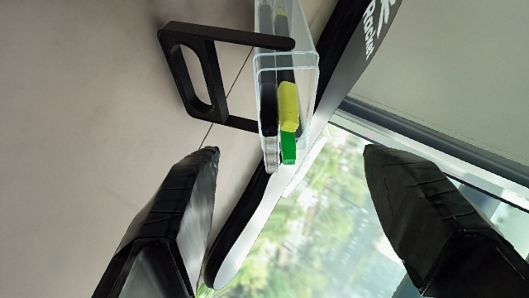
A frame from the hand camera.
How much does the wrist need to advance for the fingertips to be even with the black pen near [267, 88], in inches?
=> Depth-wise, along the approach, the black pen near [267, 88] lies in front of the fingers by 2.0in.
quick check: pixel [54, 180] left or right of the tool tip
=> The side of the gripper that pixel [54, 180] is on is the left.
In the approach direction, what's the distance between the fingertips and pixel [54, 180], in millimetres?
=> The remaining forward travel before the fingers are even with pixel [54, 180] is 38mm.
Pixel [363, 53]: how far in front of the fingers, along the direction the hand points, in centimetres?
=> The approach-axis offset between the TCP and pixel [363, 53] is 36.0cm.
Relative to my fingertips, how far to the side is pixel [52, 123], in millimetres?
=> The TCP must translate sideways to align with pixel [52, 123], by 135mm to the left.
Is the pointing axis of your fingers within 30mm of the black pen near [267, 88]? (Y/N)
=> Y
